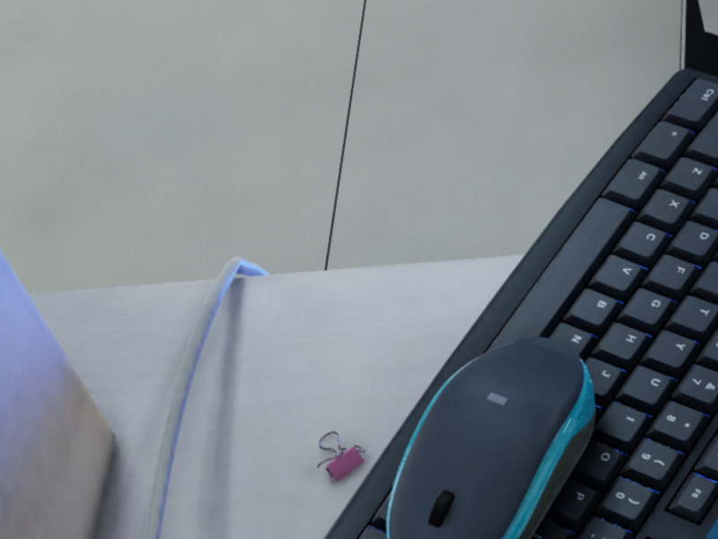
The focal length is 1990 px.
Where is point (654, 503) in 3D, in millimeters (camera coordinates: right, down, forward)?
(109, 86, 734)

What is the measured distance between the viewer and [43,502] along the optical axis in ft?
2.744

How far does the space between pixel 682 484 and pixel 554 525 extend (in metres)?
0.050

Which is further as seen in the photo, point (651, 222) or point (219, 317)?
point (219, 317)

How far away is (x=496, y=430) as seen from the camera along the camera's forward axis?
72.4cm

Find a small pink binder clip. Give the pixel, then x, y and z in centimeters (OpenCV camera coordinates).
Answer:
(343,462), at (-0.7, 8.4, 86.9)

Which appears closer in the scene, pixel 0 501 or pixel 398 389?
pixel 0 501

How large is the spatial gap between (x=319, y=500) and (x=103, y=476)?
10.4 centimetres

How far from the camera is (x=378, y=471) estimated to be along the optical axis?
2.546 ft

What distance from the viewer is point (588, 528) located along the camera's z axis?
0.731 meters

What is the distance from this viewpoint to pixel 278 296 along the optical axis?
0.944 m

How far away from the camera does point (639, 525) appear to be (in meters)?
0.729

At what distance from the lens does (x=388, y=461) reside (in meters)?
0.778

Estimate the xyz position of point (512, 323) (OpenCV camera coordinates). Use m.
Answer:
(0.062, 0.022, 0.798)

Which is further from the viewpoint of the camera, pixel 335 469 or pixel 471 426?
pixel 335 469

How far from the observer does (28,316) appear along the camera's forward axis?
2.733ft

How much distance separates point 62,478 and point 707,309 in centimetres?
28.4

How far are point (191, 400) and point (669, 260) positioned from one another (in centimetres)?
24.4
